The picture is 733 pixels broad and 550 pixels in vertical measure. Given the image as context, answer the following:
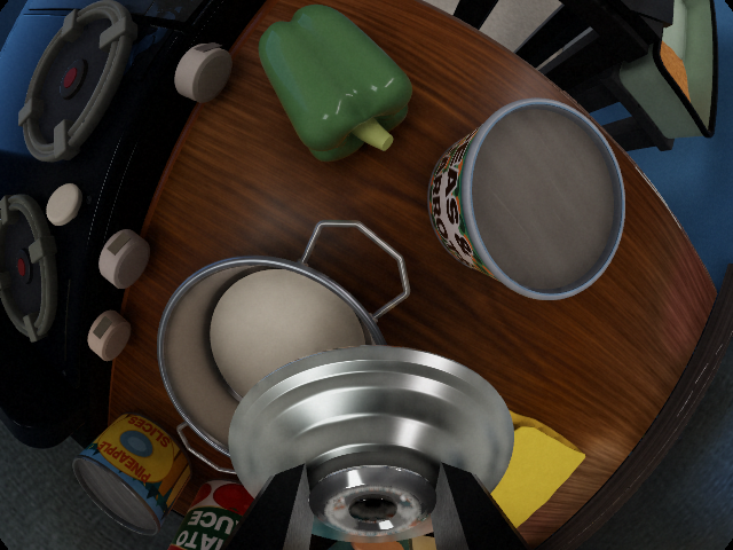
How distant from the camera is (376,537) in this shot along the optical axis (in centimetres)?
8.6

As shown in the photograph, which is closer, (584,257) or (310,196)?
(584,257)

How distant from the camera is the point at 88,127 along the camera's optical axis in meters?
0.09

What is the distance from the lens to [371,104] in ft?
0.29

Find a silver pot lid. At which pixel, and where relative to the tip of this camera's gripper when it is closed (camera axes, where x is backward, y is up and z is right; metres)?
[363, 394], offset (0.001, 0.032, -0.002)

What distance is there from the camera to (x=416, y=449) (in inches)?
2.75

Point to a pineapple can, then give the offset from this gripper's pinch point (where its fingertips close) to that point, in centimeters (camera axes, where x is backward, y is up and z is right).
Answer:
[128, 439], offset (-5.5, -3.6, -14.3)

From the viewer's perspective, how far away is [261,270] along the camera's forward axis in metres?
0.14

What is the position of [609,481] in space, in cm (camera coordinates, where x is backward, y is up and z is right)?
(-17.3, -18.5, 21.8)

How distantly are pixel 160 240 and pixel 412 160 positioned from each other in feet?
0.42

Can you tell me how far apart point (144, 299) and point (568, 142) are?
0.20m

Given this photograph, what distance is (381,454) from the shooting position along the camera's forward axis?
69 millimetres

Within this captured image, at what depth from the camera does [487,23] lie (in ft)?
2.30

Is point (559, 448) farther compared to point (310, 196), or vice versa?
point (559, 448)

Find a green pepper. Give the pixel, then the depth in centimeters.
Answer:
[345,94], 8.6 centimeters

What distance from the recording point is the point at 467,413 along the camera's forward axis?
0.07 metres

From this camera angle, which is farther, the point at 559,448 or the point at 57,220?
the point at 559,448

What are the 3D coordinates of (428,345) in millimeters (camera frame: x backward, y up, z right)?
(-145, -34, 30)

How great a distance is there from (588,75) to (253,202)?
31.4cm

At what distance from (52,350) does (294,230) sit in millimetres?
179
